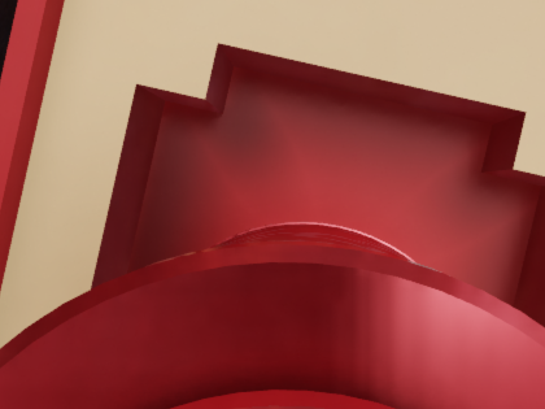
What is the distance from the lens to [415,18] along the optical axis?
0.662ft

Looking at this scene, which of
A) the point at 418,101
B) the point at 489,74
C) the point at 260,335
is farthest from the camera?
the point at 418,101

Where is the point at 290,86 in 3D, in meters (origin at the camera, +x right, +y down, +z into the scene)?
(0.005, -0.032, 0.242)

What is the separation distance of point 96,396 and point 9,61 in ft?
0.384

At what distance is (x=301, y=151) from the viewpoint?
24.2 centimetres

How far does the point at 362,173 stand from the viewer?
9.51 inches

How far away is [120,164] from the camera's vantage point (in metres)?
0.206

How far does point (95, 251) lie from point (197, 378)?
0.115m

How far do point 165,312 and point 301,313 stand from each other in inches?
0.56

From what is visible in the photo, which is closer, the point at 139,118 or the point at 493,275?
the point at 139,118

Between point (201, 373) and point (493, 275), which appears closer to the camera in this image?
point (201, 373)

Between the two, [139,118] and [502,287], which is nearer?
[139,118]

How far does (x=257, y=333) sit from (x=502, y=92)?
0.125 m

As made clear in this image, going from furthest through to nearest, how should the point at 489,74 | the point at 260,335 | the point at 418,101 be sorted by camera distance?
the point at 418,101, the point at 489,74, the point at 260,335

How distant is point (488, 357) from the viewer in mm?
94

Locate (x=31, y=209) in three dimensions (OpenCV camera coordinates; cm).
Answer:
(-5.5, 0.1, 20.6)

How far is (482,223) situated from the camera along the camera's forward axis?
240 mm

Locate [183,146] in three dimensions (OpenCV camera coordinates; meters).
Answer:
(-0.024, -0.016, 0.244)

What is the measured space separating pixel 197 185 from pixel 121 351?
150 mm

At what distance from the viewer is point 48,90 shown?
0.205 metres

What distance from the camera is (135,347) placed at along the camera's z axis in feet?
0.312

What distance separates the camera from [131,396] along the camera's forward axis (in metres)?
0.095

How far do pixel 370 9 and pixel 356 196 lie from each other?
57 millimetres
